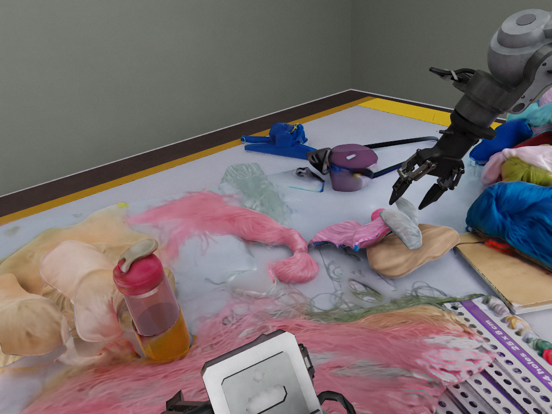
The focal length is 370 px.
> In this picture, how far from the camera is the purple case at column 357, row 163?
975 mm
> Which one is farther, camera-wise: point column 264, row 154 or point column 312, row 163?
point column 264, row 154
> From where this photo was taken, how far away is point column 506, row 173?
764 mm
